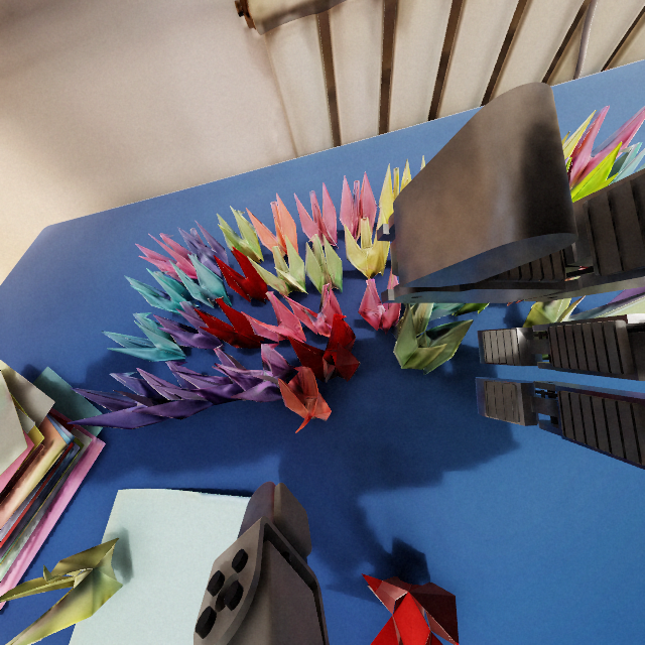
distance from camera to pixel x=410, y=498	14.3 cm
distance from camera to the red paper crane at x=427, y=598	9.9 cm
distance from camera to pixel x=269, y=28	25.7 cm
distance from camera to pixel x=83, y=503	18.4 cm
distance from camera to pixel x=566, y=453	13.8 cm
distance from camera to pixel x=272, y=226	29.6 cm
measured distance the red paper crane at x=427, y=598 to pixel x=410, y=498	4.6 cm
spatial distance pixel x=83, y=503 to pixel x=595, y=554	37.9 cm
